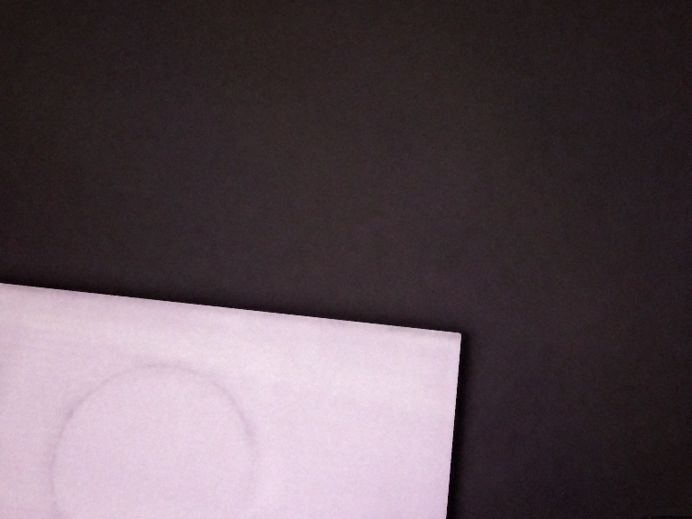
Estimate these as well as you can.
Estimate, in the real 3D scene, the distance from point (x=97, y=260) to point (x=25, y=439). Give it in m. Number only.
0.061
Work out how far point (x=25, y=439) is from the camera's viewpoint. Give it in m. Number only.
0.248
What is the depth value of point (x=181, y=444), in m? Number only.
0.246
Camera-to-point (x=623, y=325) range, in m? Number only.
0.259
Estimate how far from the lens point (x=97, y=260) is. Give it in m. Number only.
0.271
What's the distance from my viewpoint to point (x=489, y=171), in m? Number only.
0.276
